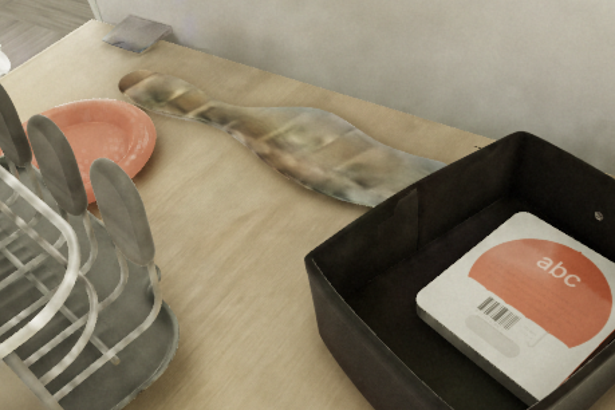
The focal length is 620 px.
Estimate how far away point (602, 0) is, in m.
0.390
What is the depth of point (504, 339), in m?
0.330
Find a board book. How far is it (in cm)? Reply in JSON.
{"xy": [503, 304], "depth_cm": 34.5}
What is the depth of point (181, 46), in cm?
60.9
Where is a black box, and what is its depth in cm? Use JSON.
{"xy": [418, 407], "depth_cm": 28.1}
